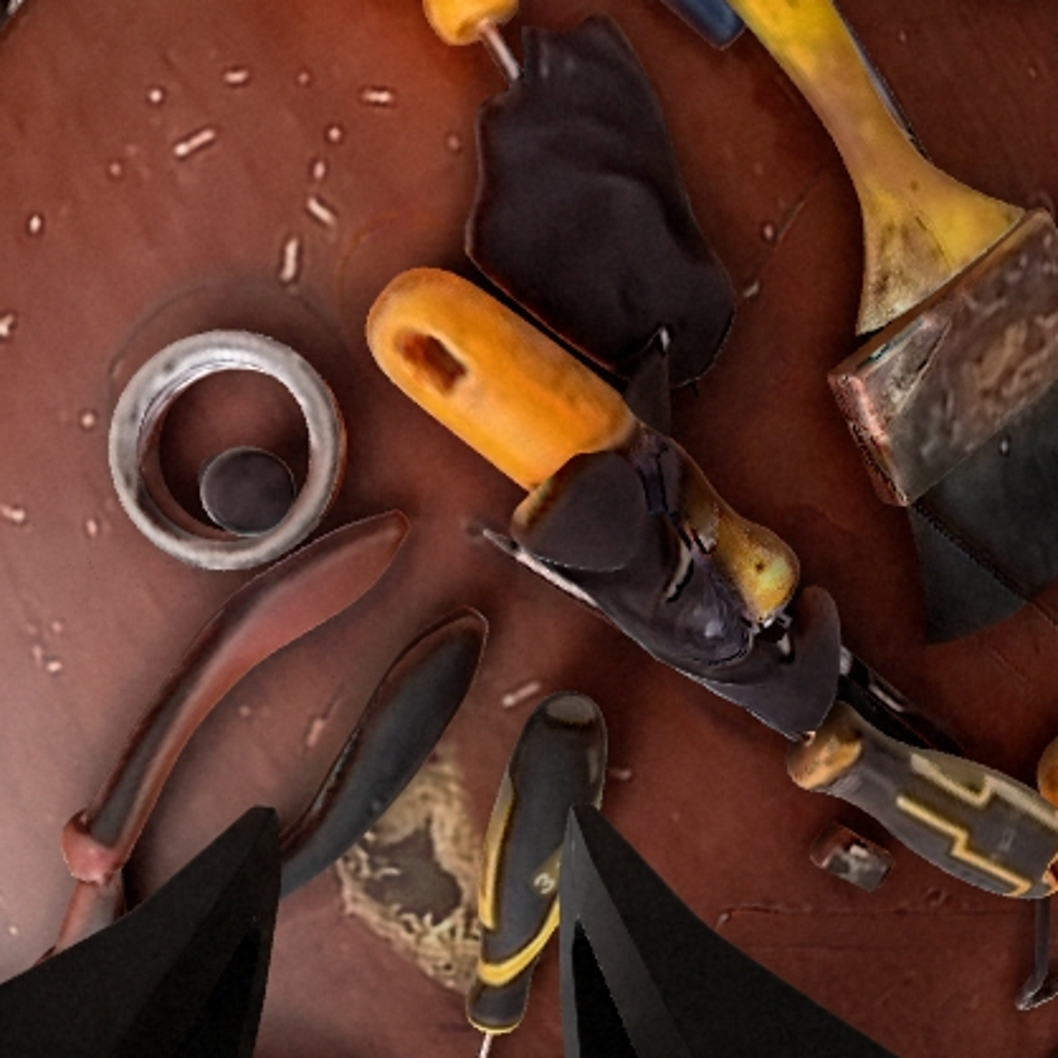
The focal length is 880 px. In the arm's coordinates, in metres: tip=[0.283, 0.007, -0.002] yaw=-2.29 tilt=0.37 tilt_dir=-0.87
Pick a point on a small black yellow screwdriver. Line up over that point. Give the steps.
Small black yellow screwdriver: at (507, 877)
Where the gripper would land: (413, 716)
Gap right in the picture ~ 0.020 m
Gap up in the picture ~ -0.032 m
Picture right, in the arm's axes = (cos(yaw), sin(yaw)) = (cos(-2.29), sin(-2.29)) = (-0.659, -0.752)
Picture up, in the arm's axes = (-sin(yaw), cos(yaw)) = (0.752, -0.659)
Move = gap right * picture right + gap up * picture up = 0.020 * (-0.659, -0.752) + (-0.032) * (0.752, -0.659) = (-0.037, 0.006) m
New position = tip + move = (0.283, 0.007) + (-0.037, 0.006) = (0.246, 0.013) m
Length of the move = sqrt((-0.037)**2 + 0.006**2) = 0.037 m
Already lined up (within 0.02 m)? 0.037 >= 0.02, so no
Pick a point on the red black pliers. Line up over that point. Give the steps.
Red black pliers: at (317, 578)
Where the gripper would land: (413, 716)
Gap right in the picture ~ -0.019 m
Gap up in the picture ~ 0.027 m
Picture right, in the arm's axes = (cos(yaw), sin(yaw)) = (cos(-2.29), sin(-2.29)) = (-0.659, -0.752)
Picture up, in the arm's axes = (-sin(yaw), cos(yaw)) = (0.752, -0.659)
Move = gap right * picture right + gap up * picture up = -0.019 * (-0.659, -0.752) + 0.027 * (0.752, -0.659) = (0.033, -0.004) m
New position = tip + move = (0.283, 0.007) + (0.033, -0.004) = (0.316, 0.003) m
Length of the move = sqrt(0.033**2 + (-0.004)**2) = 0.033 m
Already lined up (within 0.02 m)? 0.033 >= 0.02, so no
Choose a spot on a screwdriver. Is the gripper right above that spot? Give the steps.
Screwdriver: at (1031, 836)
Where the gripper would land: (413, 716)
Gap right in the picture ~ 0.141 m
Gap up in the picture ~ -0.032 m
Picture right, in the arm's axes = (cos(yaw), sin(yaw)) = (cos(-2.29), sin(-2.29)) = (-0.659, -0.752)
Picture up, in the arm's axes = (-sin(yaw), cos(yaw)) = (0.752, -0.659)
Move = gap right * picture right + gap up * picture up = 0.141 * (-0.659, -0.752) + (-0.032) * (0.752, -0.659) = (-0.117, -0.085) m
New position = tip + move = (0.283, 0.007) + (-0.117, -0.085) = (0.166, -0.078) m
Length of the move = sqrt((-0.117)**2 + (-0.085)**2) = 0.145 m
Lined up (within 0.02 m)? 0.145 >= 0.02, so no
